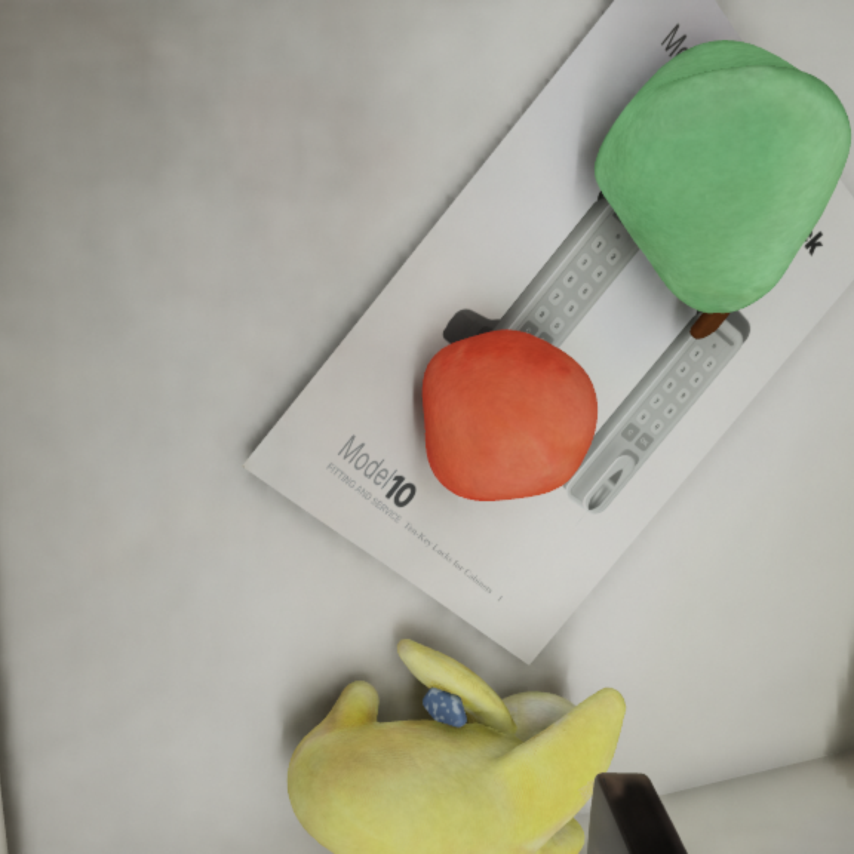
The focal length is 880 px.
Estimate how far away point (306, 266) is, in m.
0.275
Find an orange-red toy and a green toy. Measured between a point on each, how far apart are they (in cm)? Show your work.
Orange-red toy: pixel (506, 399), depth ≈ 25.5 cm
Green toy: pixel (764, 156), depth ≈ 24.0 cm
Gap across the image ≈ 9.4 cm
Depth gap = 25.5 - 24.0 = 1.5 cm
Distance = √(gap across the image² + depth gap²) = √(9.4² + 1.5²) = 9.5 cm
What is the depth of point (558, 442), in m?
0.253
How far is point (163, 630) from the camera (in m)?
0.300
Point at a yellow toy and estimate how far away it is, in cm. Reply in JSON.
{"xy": [361, 804], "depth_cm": 28.5}
